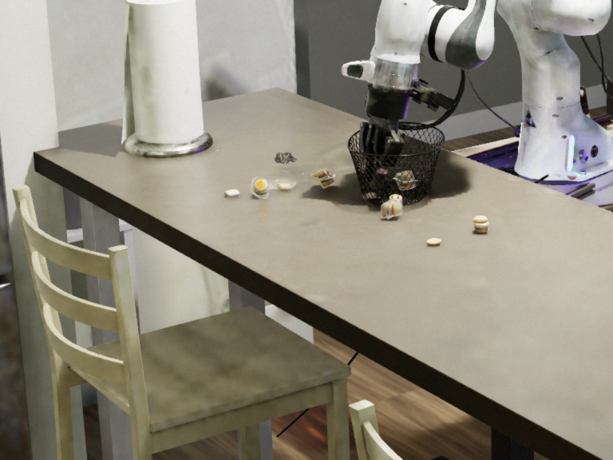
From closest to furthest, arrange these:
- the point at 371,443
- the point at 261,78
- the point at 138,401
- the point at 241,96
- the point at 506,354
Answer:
the point at 371,443
the point at 506,354
the point at 138,401
the point at 241,96
the point at 261,78

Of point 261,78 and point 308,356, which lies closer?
point 308,356

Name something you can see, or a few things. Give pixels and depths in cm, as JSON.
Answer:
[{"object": "wooden chair", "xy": [187, 369], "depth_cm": 329.1}, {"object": "white paper towel roll", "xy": [147, 105], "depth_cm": 354.1}, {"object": "silver paper towel holder", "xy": [148, 148], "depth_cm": 355.0}]

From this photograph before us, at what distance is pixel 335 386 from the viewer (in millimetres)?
3268

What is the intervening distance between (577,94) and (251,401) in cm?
87.4

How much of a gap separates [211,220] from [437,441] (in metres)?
1.39

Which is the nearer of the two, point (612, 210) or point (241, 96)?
point (612, 210)

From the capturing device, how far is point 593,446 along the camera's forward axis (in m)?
2.28

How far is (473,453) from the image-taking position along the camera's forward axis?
4.30m

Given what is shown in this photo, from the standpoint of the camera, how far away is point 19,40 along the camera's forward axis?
3.54 m

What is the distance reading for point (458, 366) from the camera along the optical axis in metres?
2.53

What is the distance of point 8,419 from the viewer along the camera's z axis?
3.69 meters

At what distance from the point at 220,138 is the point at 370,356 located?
109.1 centimetres

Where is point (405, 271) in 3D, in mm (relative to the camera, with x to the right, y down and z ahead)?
(160, 67, 2894)

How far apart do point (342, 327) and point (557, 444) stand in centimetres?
50.1

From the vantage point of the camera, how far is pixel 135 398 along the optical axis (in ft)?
10.01

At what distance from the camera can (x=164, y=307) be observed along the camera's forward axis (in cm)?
469.9

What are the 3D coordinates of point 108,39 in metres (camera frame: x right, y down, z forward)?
(-0.485, -0.466, 4.411)
